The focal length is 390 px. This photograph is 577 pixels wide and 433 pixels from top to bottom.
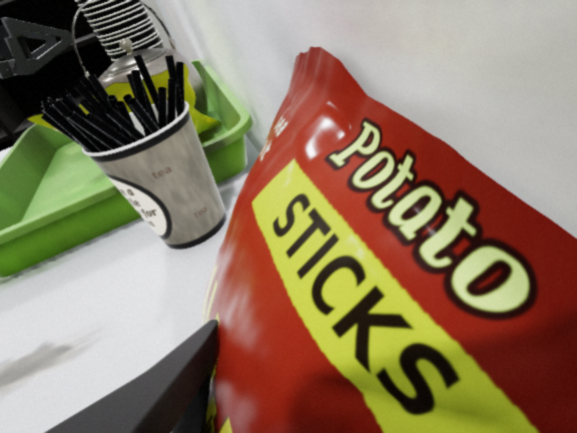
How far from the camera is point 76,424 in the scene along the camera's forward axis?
0.061 metres

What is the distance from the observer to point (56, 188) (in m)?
0.467

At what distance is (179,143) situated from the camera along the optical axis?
0.250 m

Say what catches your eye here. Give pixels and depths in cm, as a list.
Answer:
- black straw [100, 137]: 22.6 cm
- grey paper cup [153, 180]: 25.1 cm

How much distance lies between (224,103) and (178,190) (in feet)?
0.633

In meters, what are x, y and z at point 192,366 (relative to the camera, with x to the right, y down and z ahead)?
(-0.020, 0.032, 0.085)

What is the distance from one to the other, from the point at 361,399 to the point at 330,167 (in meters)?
0.050

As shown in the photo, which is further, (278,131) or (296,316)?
(278,131)

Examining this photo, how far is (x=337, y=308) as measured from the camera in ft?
0.208

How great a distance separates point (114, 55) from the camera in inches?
20.38

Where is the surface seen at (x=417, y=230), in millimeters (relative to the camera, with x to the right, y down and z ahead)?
(20, 2, 60)

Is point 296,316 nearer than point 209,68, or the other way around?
point 296,316

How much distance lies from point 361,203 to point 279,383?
3.5 cm

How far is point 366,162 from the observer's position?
0.270 feet

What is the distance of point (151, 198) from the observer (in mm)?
259

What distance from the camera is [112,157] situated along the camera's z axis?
238 millimetres

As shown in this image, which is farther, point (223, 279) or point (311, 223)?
point (223, 279)

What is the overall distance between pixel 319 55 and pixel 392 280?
0.084m
